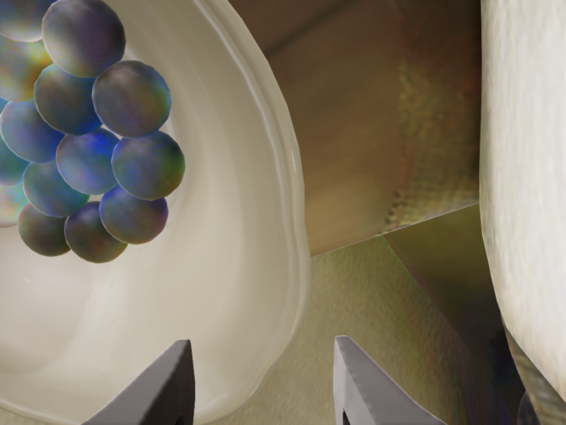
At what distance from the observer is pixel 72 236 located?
0.20 meters

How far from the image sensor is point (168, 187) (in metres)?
0.17

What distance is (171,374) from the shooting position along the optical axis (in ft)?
0.30

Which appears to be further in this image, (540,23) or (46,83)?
(46,83)

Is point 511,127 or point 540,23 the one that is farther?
point 511,127

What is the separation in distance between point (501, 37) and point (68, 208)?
0.483 feet

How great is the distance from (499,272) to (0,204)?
17.2 cm

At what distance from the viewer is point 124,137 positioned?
170 millimetres

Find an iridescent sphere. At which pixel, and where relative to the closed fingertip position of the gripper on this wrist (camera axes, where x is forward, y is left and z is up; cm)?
(81,30), offset (3.7, 5.1, 8.1)

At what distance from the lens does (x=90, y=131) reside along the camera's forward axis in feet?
0.58

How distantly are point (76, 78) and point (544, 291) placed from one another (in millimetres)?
140

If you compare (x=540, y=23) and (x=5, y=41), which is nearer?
(x=540, y=23)

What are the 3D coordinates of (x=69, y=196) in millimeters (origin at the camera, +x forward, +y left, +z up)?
(191, 74, 5)

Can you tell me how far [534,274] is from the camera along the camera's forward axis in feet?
0.41

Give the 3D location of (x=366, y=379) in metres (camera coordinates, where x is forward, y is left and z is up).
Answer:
(0.088, -0.013, -0.026)

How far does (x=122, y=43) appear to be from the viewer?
6.34 inches

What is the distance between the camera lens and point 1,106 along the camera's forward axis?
18.3 centimetres

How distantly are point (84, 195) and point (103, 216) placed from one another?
0.047ft
